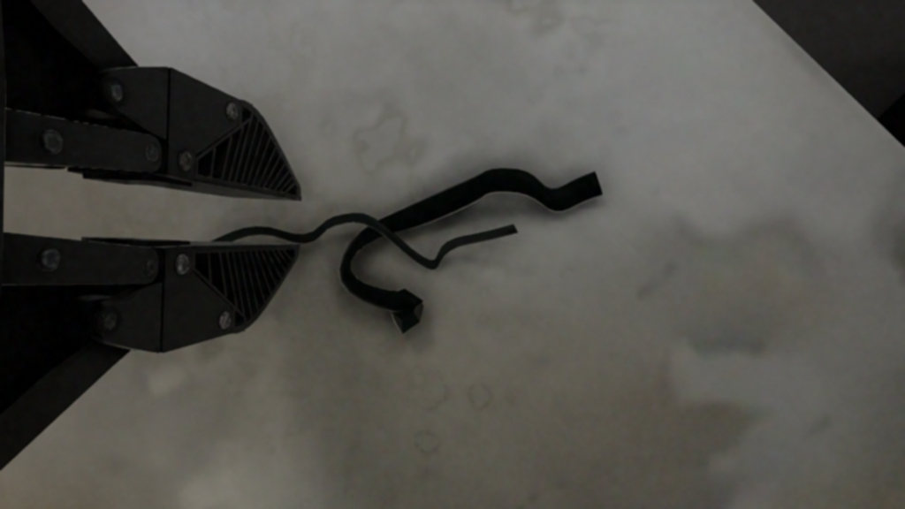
* **L/R offset from the fingertips to the black tie at <239, 233>:** Left: 17 mm
* **fingertip-to-surface at <529, 327> displacement:** Right: 91 mm, then down: 32 mm, then forward: 20 mm
* **the surface at <614, 170> distance from fingertips:** 124 mm
* **end effector tip to the surface at <546, 259> distance:** 99 mm
